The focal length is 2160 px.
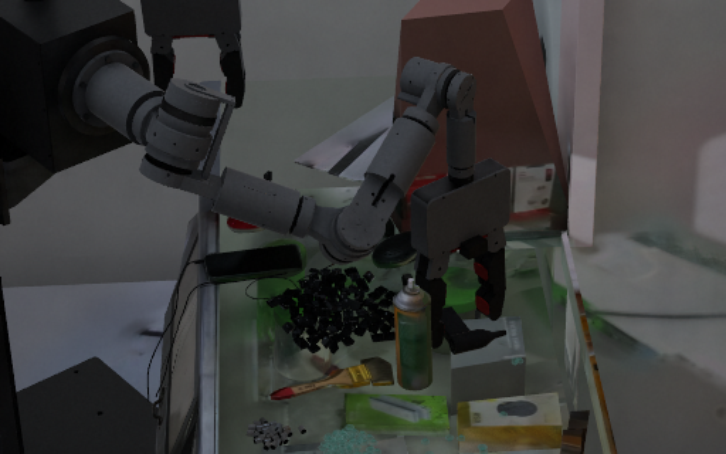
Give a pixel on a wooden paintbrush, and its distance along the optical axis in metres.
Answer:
(369,372), 3.579 metres

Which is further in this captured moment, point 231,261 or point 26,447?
point 26,447

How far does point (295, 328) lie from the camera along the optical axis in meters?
3.689

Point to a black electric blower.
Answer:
(454,328)

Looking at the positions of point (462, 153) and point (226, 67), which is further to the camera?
point (226, 67)

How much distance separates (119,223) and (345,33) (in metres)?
0.740

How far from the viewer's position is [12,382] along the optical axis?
149.34 inches

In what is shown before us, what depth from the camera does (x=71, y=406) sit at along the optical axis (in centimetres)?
421.1

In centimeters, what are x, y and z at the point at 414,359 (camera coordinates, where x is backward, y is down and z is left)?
(-351.1, 21.6, -8.4)

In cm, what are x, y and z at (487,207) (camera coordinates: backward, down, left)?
(-354.0, -3.1, -20.3)

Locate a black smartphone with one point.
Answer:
(278,257)

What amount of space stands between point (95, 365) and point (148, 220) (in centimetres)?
91.5

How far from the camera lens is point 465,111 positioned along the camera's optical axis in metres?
3.434

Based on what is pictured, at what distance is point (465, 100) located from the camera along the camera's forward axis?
3416 millimetres

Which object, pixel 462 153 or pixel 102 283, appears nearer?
pixel 462 153

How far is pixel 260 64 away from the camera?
4.969m

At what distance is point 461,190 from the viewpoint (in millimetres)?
3483

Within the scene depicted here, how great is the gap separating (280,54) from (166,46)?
1.008 meters

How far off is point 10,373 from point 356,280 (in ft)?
2.060

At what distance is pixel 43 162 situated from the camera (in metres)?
3.546

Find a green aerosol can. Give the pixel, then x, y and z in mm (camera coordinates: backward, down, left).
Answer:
(420, 318), at (-3468, 147, -92)
